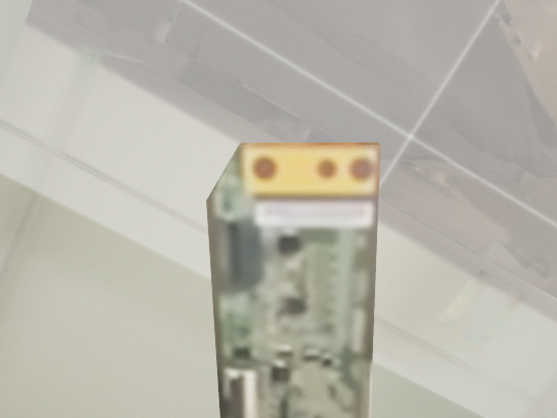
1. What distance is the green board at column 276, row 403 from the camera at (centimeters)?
That's 11.6 centimeters.
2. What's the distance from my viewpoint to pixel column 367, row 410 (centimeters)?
11.5 centimeters, roughly.
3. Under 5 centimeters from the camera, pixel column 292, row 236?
No.
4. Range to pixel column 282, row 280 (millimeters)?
It's 105 millimeters away.
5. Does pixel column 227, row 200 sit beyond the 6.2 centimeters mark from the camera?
Yes.
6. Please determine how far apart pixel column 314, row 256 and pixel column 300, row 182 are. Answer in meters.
Roughly 0.018 meters in a straight line.
